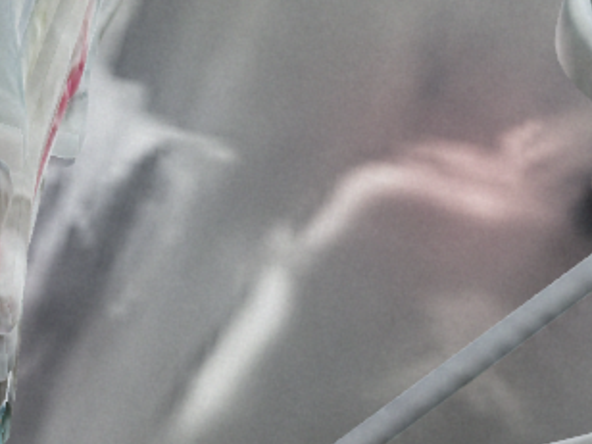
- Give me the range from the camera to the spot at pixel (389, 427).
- 2.03 meters
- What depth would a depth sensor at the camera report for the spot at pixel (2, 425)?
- 2.04 meters
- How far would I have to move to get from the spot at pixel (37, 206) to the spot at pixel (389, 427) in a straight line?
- 0.30 meters
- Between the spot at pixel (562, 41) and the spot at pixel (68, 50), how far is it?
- 0.63 meters
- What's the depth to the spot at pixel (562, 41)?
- 1.48 meters
